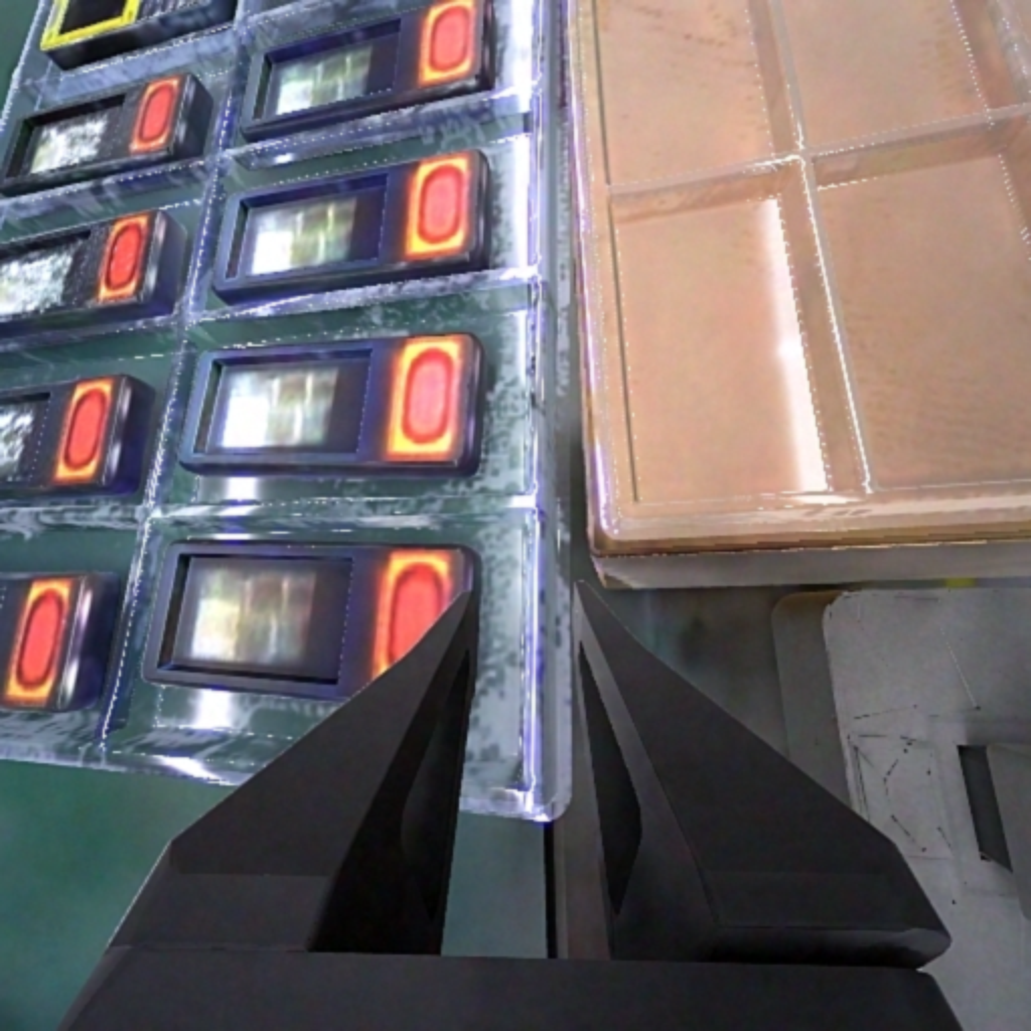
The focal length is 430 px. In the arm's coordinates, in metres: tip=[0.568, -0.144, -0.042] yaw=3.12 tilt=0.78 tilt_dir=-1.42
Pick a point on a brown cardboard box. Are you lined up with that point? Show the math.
Brown cardboard box: pixel (963, 534)
Spot straight below the gripper: (536, 603)
Error right in the image ≈ 0.156 m
Error up in the image ≈ 0.027 m
Image right, in the arm's axes = (cos(yaw), sin(yaw)) = (cos(3.12), sin(3.12)) = (-1.000, 0.022)
Image up, in the arm's axes = (-sin(yaw), cos(yaw)) = (-0.022, -1.000)
Move = error right · image right + error up · image up = 0.156 · (-1.000, 0.022) + 0.027 · (-0.022, -1.000) = (-0.157, -0.024) m
New position = tip + move = (0.568, -0.144) + (-0.157, -0.024) = (0.411, -0.168) m
Distance to move = √((-0.157)² + (-0.024)²) = 0.159 m
Lined up (within 0.02 m)? 0.159 ≥ 0.02, so no
